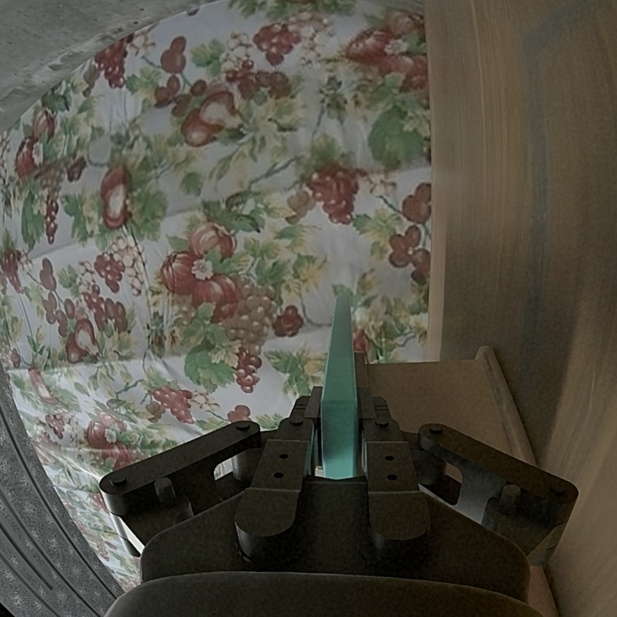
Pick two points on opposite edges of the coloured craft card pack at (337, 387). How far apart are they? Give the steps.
Real size ≈ 1.3 cm
Edges: (322, 387), (356, 387)
Size in pixels = 356 - 322 = 34 px
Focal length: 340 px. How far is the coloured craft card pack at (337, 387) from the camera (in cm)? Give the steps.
Depth = focal length · real size / size in pixels = 340 · 1.3 / 34 = 13.0 cm
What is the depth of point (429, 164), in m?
0.425
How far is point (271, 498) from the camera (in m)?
0.063
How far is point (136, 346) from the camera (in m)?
0.459
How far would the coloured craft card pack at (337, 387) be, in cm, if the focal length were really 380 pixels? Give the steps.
Depth = focal length · real size / size in pixels = 380 · 1.3 / 34 = 14.5 cm
